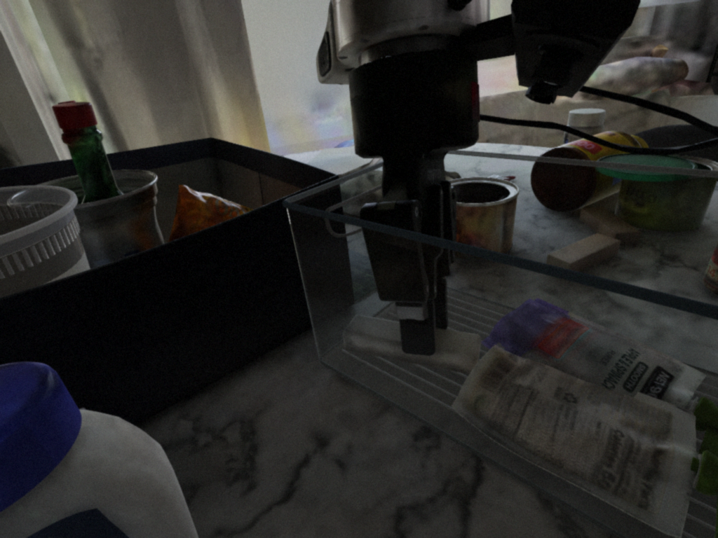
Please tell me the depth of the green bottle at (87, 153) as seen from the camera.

Around 27.6 centimetres.

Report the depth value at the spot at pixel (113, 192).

Around 29.6 centimetres.

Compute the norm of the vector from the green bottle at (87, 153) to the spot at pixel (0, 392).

Around 23.5 centimetres.

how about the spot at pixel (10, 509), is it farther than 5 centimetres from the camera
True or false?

True.

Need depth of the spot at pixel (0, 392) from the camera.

Around 9.6 centimetres.

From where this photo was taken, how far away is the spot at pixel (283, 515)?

Around 19.9 centimetres.

